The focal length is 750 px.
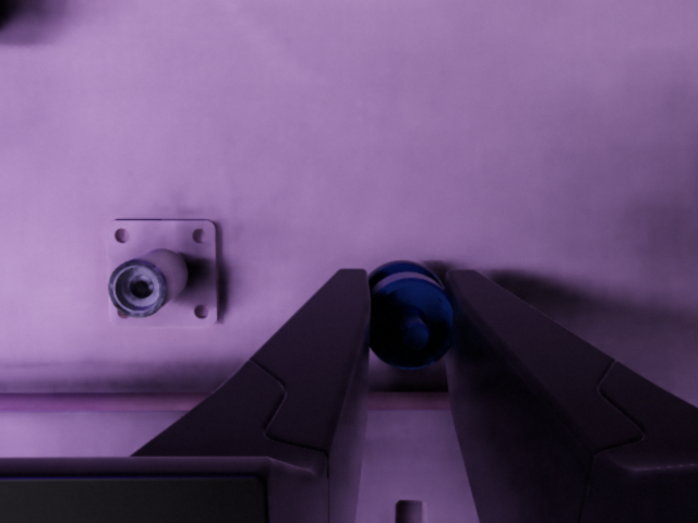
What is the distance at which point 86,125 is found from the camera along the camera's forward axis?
12.0 centimetres

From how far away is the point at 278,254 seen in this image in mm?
123

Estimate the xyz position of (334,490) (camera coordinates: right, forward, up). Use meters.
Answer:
(-0.001, 0.065, -0.020)

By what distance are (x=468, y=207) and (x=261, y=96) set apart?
0.125 feet

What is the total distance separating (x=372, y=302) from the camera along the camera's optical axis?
0.10 meters

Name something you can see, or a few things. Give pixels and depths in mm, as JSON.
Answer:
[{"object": "blue cylindrical connector", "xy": [409, 327], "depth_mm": 93}]

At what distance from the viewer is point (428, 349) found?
10.2 centimetres

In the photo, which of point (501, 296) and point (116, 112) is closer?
point (501, 296)

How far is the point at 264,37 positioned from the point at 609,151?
0.06 m

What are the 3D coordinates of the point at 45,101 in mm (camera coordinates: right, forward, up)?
(-48, 120, 25)

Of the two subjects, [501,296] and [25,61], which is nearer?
[501,296]

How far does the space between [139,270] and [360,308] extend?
37 millimetres

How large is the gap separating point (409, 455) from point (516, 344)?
0.05m

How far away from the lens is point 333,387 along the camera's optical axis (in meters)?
0.07

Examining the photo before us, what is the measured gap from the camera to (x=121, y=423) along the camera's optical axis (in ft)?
0.39

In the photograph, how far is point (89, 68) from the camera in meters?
0.12

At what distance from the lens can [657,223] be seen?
12.3 centimetres

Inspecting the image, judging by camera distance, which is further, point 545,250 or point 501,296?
point 545,250
